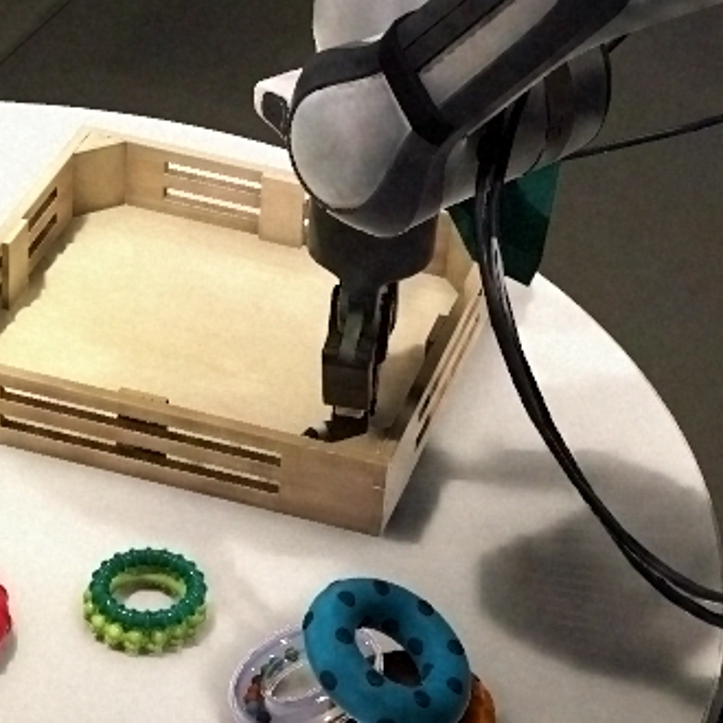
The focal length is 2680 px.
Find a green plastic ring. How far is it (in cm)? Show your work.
Position in the image: (99, 575)
Opposite edges: (87, 589), (208, 589)
Size in the image = 208 - 87 = 121 px
Real size ≈ 6.5 cm
Distance from the camera = focal length × real size / size in the image = 2680 × 6.5 / 121 = 144.0 cm
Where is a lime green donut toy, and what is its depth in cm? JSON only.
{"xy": [169, 636], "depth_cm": 144.8}
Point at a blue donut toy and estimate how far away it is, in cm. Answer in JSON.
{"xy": [360, 603], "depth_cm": 139.1}
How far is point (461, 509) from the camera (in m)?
1.576
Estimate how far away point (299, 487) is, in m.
1.542
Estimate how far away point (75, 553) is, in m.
1.512
